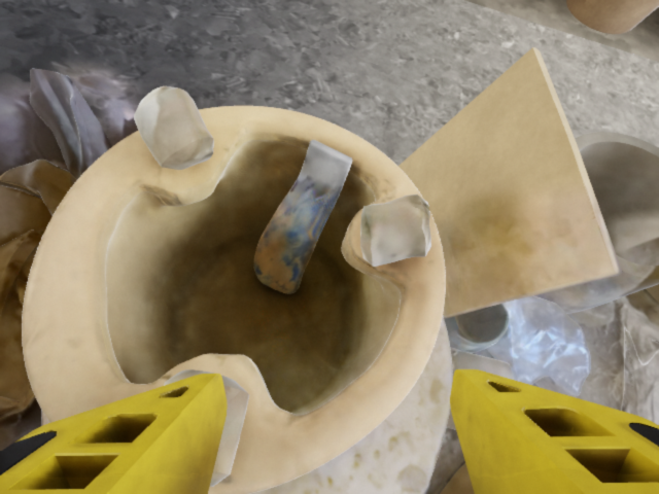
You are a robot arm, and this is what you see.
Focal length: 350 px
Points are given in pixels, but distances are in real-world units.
<question>How far is pixel <171, 423> from pixel <112, 382>?</question>
<answer>About 0.166 metres</answer>
<question>Estimate how far from the lens pixel <428, 310> is.</question>
<answer>About 0.234 metres</answer>
<question>Give me the difference in range between pixel <164, 216> and pixel <112, 382>, the first being farther.</question>
<answer>About 0.121 metres</answer>
<question>Distance from camera to pixel <568, 291> minus distance to pixel <228, 196>: what is it?</question>
<answer>About 0.209 metres</answer>
<question>Depth estimate for pixel <83, 393>, please.</question>
<answer>About 0.188 metres</answer>
<question>how far away is pixel <171, 423> from the camera in this shot</question>
<answer>About 0.066 metres</answer>
